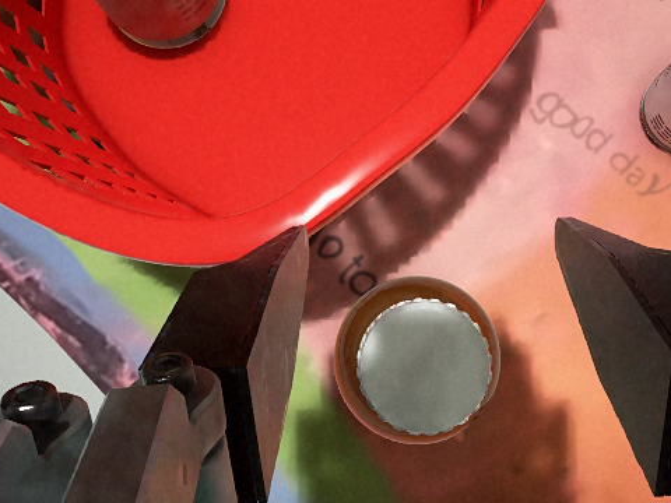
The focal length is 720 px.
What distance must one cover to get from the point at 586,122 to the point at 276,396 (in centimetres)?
22.6

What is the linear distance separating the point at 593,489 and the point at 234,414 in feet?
0.742

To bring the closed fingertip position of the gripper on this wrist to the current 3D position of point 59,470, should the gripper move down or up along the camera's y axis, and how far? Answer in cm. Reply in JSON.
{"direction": "down", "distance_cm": 2.4}

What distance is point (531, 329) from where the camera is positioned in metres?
0.277

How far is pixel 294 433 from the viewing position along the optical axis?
0.915 feet

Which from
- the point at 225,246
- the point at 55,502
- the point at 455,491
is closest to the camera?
the point at 55,502

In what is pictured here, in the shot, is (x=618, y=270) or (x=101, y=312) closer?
(x=618, y=270)

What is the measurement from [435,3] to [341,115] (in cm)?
6.0

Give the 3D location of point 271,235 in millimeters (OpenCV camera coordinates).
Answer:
(-14, -3, 157)

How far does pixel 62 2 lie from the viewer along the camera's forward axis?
0.298 m

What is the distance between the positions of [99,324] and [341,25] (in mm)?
153

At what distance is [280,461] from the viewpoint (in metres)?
0.278

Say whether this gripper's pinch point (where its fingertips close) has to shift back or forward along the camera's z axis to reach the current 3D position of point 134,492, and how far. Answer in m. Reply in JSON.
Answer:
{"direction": "back", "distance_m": 0.086}

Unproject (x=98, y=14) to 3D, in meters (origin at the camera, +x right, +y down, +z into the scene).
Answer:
(-0.096, -0.097, 0.300)

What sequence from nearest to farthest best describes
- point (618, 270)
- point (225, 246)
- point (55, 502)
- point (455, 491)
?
point (55, 502) < point (618, 270) < point (225, 246) < point (455, 491)

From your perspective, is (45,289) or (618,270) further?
(45,289)

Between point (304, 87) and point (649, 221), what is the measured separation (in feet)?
0.484

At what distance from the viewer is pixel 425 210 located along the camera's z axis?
28.5cm

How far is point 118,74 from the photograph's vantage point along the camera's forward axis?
296 millimetres

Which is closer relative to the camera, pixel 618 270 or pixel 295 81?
pixel 618 270

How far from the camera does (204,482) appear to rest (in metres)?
0.076

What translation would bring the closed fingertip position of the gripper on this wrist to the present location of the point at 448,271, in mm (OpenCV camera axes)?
(26, 11, 143)

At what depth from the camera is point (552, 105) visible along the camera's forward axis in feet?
0.937

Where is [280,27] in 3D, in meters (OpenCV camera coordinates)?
(-0.022, -0.091, 0.294)

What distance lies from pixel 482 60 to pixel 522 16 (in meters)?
0.014

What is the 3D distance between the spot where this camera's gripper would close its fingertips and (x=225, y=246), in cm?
4.6

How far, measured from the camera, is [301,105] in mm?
289
